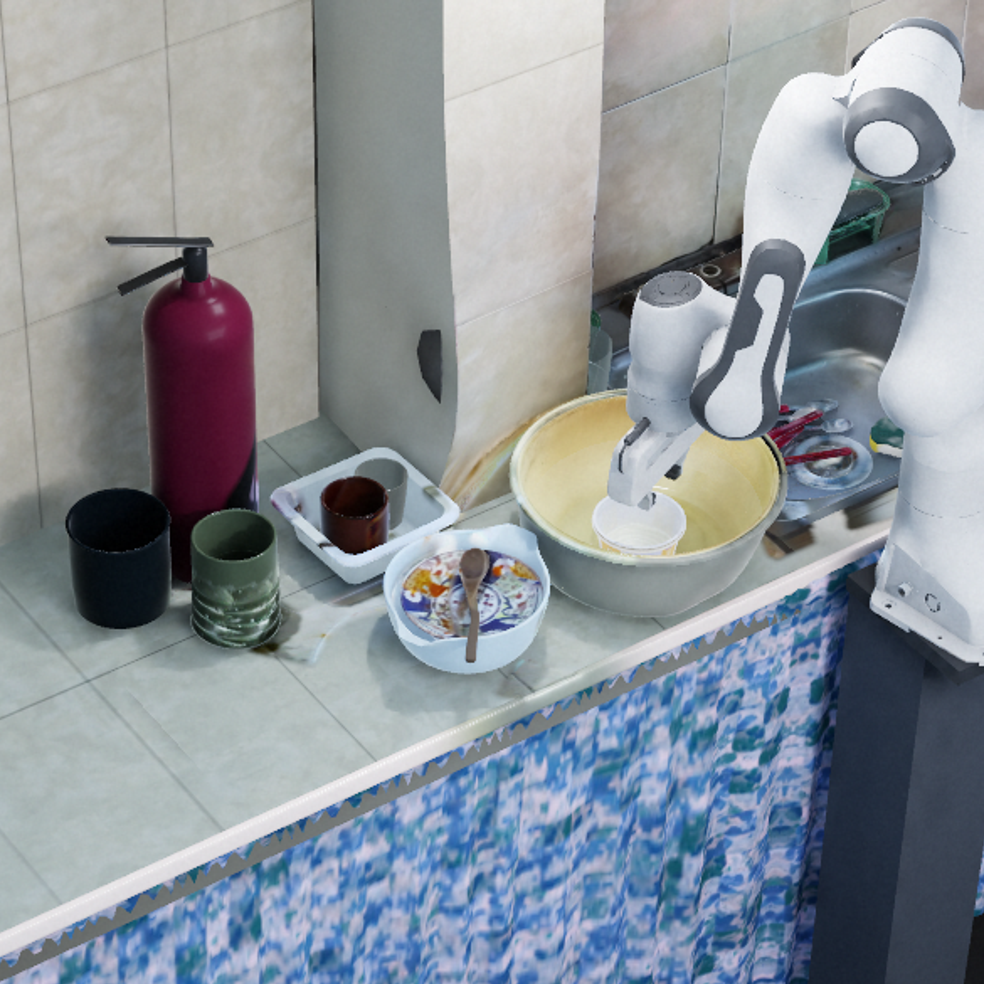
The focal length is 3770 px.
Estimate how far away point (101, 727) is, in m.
4.218
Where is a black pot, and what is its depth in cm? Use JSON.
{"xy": [132, 574], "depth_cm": 428.3}
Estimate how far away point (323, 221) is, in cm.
445.9
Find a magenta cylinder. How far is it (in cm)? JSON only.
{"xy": [195, 399], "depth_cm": 422.0}
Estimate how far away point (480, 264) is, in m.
4.266
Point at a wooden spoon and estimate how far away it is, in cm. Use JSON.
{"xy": [473, 566], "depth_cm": 433.0}
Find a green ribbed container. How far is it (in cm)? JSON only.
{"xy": [241, 584], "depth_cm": 425.5}
